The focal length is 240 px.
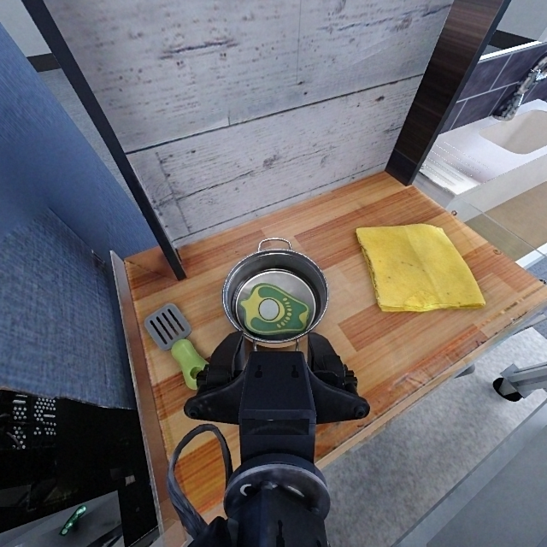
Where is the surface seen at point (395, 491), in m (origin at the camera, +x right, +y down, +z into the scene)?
(0.286, 0.510, 0.569)

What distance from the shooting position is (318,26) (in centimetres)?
19.2

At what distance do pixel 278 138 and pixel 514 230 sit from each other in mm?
437

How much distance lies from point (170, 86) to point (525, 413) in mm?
1023

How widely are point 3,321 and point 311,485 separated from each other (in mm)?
194

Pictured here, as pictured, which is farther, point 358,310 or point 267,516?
point 358,310

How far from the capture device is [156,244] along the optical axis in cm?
69.7

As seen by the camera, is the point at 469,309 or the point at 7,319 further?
the point at 469,309

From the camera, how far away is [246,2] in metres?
0.163

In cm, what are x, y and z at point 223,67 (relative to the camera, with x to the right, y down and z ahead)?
(-3.8, -15.6, 18.3)

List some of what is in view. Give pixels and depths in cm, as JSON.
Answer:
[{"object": "green block", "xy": [269, 309], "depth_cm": 22.5}, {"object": "yellow towel", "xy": [408, 279], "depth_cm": 26.2}, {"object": "spatula", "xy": [184, 345], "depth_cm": 21.5}]

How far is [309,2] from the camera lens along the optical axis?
0.178m

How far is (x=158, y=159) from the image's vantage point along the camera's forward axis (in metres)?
0.211

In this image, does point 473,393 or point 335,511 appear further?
point 473,393

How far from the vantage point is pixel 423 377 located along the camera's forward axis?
0.699 feet

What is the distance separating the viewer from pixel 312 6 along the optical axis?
0.593 ft

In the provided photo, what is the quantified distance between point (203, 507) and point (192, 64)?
313 mm

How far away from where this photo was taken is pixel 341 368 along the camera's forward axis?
0.476ft
